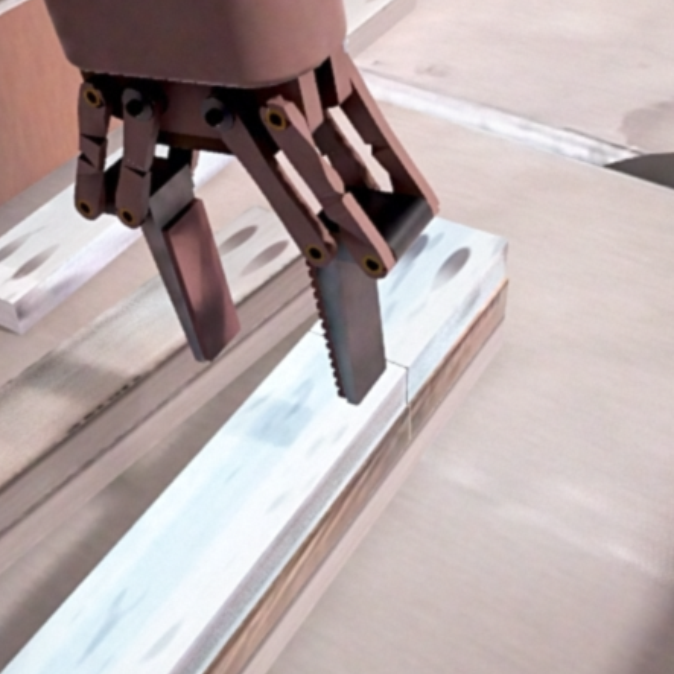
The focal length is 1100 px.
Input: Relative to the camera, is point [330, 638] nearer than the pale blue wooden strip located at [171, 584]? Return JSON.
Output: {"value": false}
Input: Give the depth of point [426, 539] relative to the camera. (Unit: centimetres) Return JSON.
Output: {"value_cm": 43}
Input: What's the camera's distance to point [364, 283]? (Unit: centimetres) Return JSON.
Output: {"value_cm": 33}
